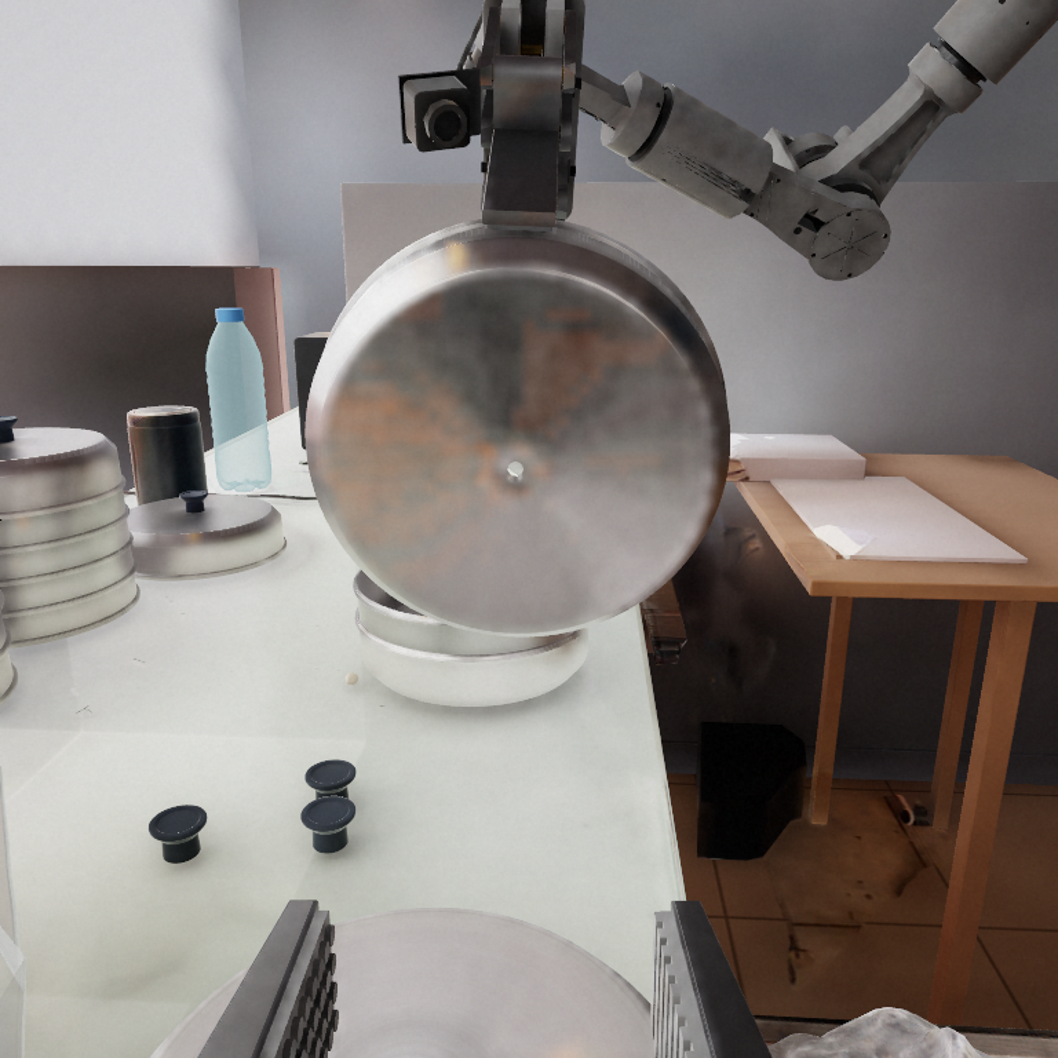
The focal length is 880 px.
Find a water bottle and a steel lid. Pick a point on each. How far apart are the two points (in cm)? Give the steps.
Water bottle: at (234, 380), depth ≈ 98.5 cm
Steel lid: at (509, 332), depth ≈ 28.2 cm
Difference in the image plane ≈ 33.9 cm
Depth difference = 98.5 − 28.2 = 70.3 cm
Distance = √(difference in the image plane² + depth difference²) = √(33.9² + 70.3²) = 78.0 cm
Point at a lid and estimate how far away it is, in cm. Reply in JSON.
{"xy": [101, 576], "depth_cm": 64.4}
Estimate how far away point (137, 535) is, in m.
0.74
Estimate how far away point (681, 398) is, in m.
0.29
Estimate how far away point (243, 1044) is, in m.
0.11
